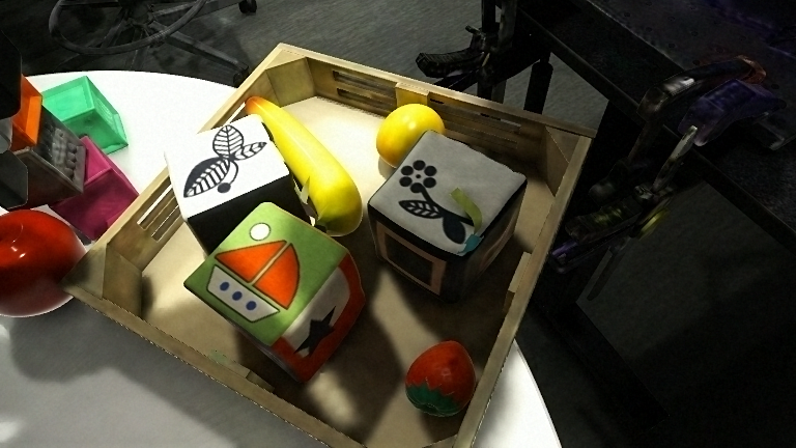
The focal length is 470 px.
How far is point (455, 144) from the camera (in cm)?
32.6
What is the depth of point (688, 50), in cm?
38.4
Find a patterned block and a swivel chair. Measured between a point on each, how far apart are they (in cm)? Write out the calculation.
Patterned block: at (438, 195), depth ≈ 30.6 cm
Swivel chair: at (138, 45), depth ≈ 138.3 cm
Offset in the image plane ≈ 94.1 cm
Depth offset = 138.3 − 30.6 = 107.7 cm
Total distance = √(offset in the image plane² + depth offset²) = √(94.1² + 107.7²) = 143.0 cm
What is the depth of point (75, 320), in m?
0.376
